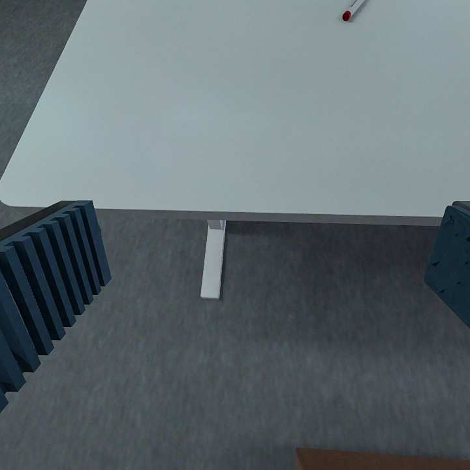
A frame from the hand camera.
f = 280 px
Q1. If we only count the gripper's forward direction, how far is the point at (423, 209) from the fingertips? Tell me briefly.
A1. The point at (423, 209) is 25.9 cm ahead.

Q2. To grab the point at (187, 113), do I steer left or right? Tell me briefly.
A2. It's left for the point at (187, 113).

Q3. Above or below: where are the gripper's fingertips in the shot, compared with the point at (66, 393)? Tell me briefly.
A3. In the shot, the gripper's fingertips are above the point at (66, 393).

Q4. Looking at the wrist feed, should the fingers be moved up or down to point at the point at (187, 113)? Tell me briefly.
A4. It's up.

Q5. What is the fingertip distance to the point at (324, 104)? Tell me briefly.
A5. The fingertips are 40.8 cm from the point at (324, 104).

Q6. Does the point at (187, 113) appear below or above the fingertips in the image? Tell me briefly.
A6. The point at (187, 113) appears above the fingertips in the image.

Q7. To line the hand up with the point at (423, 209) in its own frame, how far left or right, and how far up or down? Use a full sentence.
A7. The gripper should go 20.4 cm to the right and 8.0 cm down.

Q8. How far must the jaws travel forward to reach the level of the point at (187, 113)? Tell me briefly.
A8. Close to 38.7 cm.

